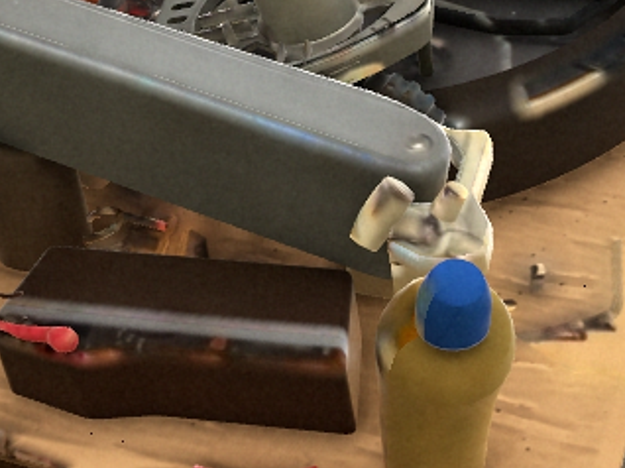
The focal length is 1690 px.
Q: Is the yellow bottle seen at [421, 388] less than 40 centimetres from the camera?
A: no
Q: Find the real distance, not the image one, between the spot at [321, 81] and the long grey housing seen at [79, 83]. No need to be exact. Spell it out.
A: twelve centimetres
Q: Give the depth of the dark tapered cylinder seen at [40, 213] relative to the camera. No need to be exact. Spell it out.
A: eighty-six centimetres
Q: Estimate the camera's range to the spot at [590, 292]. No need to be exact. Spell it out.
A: eighty-two centimetres
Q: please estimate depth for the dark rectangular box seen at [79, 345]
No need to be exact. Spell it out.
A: seventy-seven centimetres
